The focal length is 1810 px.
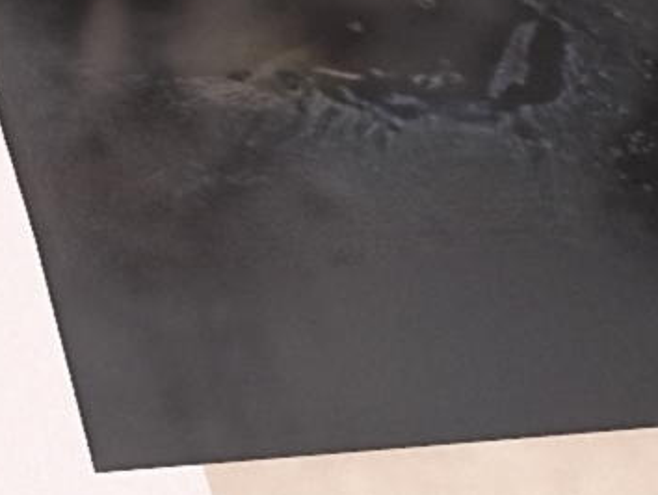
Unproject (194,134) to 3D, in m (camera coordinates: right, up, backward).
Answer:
(-0.048, 0.040, -0.642)

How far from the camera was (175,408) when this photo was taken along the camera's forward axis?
1.793 ft

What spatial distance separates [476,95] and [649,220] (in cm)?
8.3

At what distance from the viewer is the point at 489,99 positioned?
27.54 inches

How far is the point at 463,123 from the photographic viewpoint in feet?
2.25

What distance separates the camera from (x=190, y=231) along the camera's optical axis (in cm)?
60.5

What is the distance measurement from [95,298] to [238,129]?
10.7 centimetres

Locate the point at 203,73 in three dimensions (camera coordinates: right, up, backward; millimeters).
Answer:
(-47, 65, -669)

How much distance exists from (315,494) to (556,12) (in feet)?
0.96

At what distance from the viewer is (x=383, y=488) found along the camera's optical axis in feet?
1.79

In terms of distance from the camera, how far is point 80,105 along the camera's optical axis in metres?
0.64

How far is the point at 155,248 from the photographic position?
1.952ft

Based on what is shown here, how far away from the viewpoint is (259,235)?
612 mm

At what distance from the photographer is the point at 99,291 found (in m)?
0.57

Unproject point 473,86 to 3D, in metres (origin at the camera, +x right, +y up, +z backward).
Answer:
(0.056, 0.062, -0.703)
